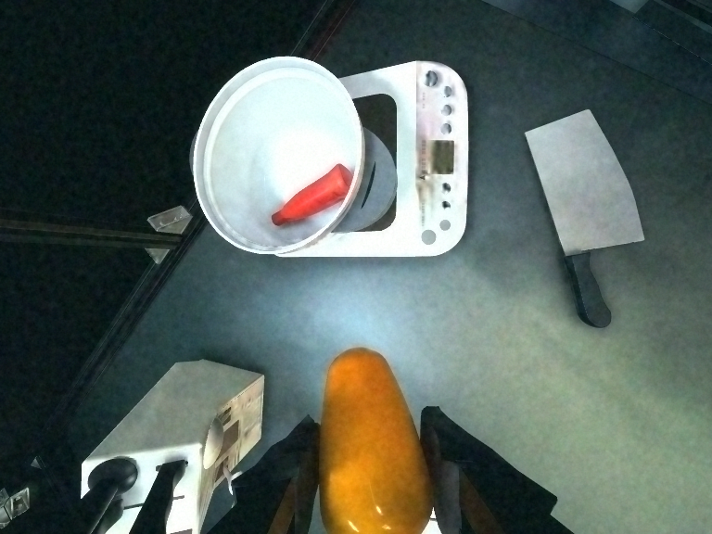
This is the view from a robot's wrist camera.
The distance from the gripper fingertips to the knife at (157, 524) is what?
about 13.4 centimeters
how much do i slide the jaws over and up or down so they're lined up on the toy spoon
left by 10.8 centimeters / down by 7.9 centimeters
How far forward must the end effector still travel before its fingertips draw even with the cleaver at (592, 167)?
about 10.0 centimeters
Tell me the sideways offset of the cleaver relative to the end effector.
right by 17.5 centimeters
